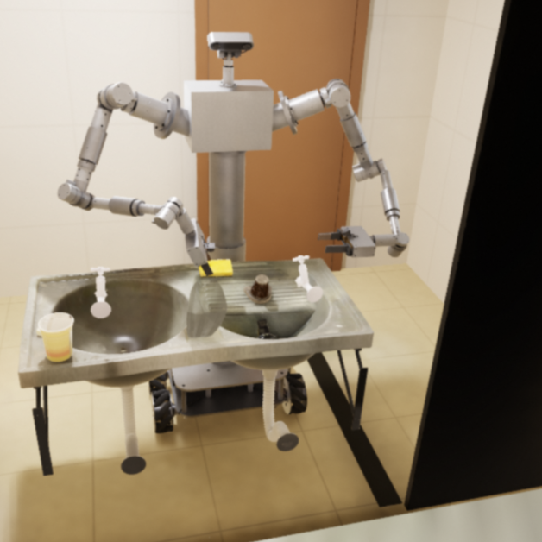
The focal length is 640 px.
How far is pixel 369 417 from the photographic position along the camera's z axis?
2.952m

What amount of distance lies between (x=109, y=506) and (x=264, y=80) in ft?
7.470

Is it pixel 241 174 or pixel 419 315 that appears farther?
pixel 419 315

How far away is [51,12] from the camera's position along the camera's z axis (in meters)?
3.105

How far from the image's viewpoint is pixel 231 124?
7.461 ft

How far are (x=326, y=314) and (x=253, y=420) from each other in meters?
0.830

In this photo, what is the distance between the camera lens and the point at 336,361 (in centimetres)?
332.4

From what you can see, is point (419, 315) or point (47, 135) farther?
point (419, 315)

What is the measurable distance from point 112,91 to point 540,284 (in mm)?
1530

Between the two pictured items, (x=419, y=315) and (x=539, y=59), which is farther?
(x=419, y=315)

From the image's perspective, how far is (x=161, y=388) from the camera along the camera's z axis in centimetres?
293.1

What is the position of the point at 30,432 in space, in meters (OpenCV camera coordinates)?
(-1.037, 0.698, 2.770)

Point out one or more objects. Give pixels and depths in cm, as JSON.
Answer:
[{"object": "white wall tap", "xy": [311, 292], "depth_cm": 193.4}, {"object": "smoky vacuum dust cup", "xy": [204, 319], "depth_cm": 191.5}, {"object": "pleated vacuum filter", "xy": [261, 282], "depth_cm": 234.5}]

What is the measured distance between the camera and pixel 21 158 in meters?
3.393

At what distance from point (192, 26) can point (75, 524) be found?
2399 millimetres

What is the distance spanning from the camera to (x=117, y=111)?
11.162 feet

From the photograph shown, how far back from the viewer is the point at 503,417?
2362 millimetres

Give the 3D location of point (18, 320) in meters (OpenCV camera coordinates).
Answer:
(-1.388, 0.273, 3.529)
